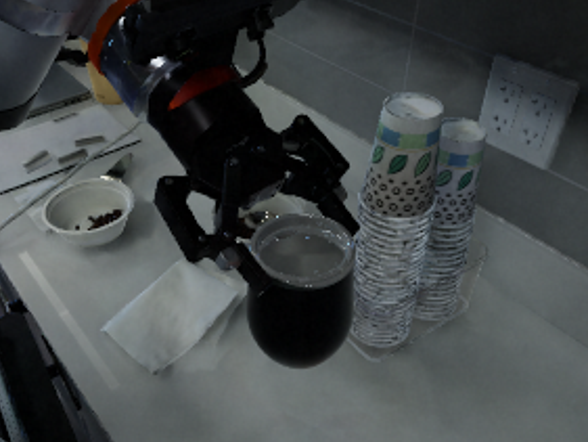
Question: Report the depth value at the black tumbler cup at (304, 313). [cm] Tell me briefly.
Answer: It's about 40.3 cm away.

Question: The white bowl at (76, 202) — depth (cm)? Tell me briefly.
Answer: The depth is 100.4 cm.

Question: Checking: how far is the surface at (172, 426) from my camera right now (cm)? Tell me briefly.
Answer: Estimated at 67.4 cm.

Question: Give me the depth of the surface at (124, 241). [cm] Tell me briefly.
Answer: Close to 96.1 cm.

